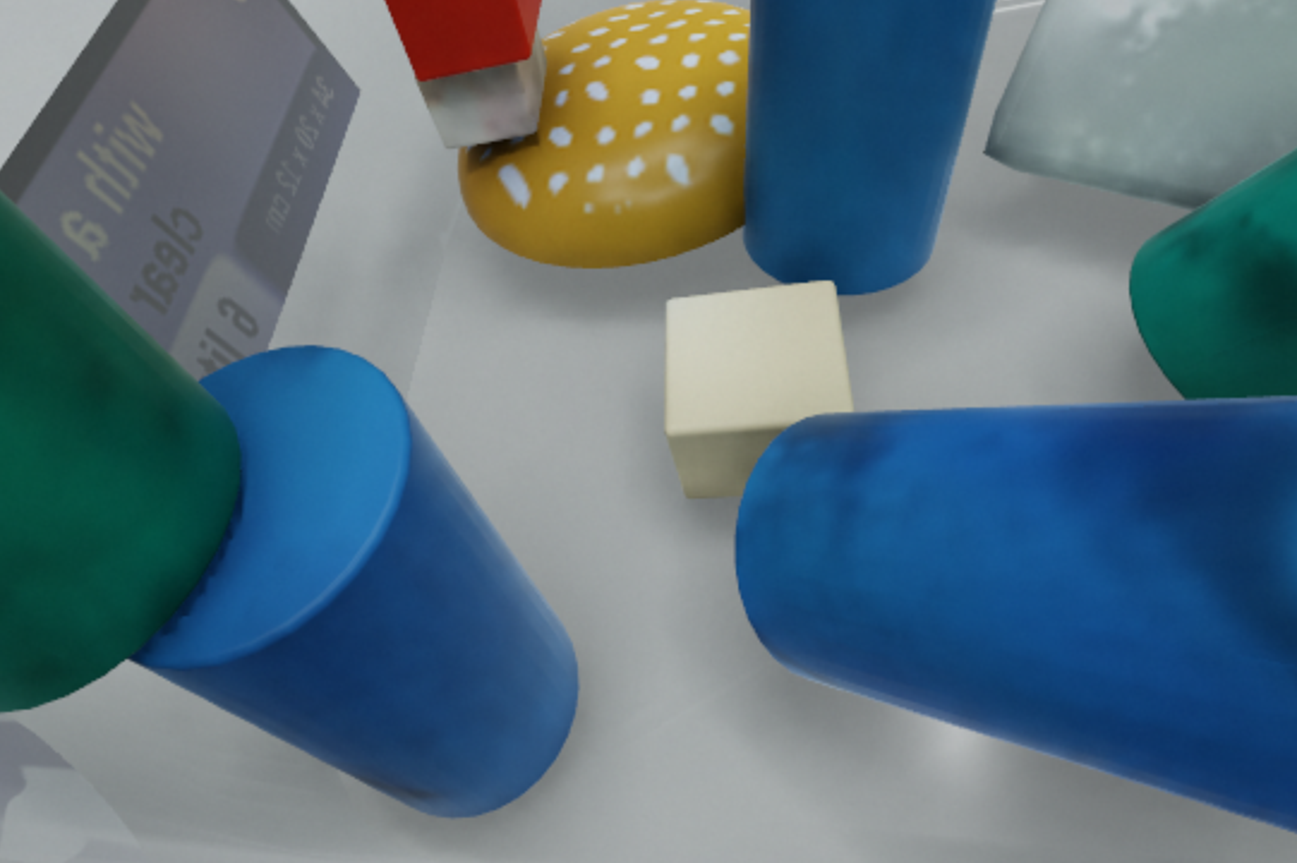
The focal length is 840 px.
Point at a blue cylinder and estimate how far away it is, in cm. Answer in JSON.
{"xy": [353, 590], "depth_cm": 6.0}
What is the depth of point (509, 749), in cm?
8.8
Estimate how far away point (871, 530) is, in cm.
7.2
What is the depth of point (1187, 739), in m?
0.053
